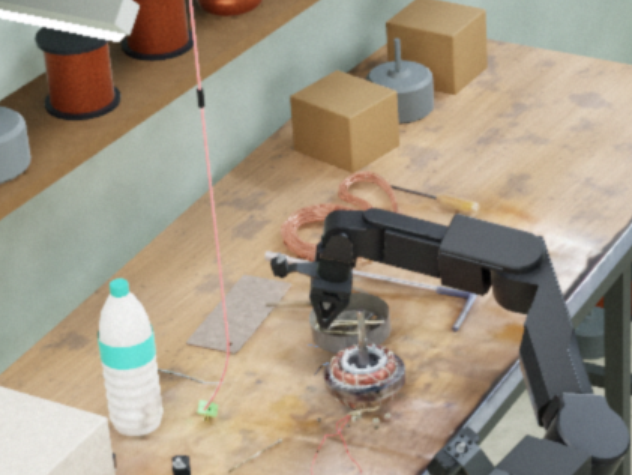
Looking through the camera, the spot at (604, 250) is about 4.27 metres away.
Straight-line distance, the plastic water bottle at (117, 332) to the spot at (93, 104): 0.42 metres.
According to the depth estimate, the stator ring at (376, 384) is 3.86 metres from the camera.
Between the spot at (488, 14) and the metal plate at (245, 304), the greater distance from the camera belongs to the spot at (488, 14).
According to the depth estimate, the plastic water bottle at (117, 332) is 3.77 metres from the camera.
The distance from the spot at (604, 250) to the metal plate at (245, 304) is 0.66 metres.
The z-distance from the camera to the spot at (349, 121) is 4.52 metres.
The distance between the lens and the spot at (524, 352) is 3.67 metres.
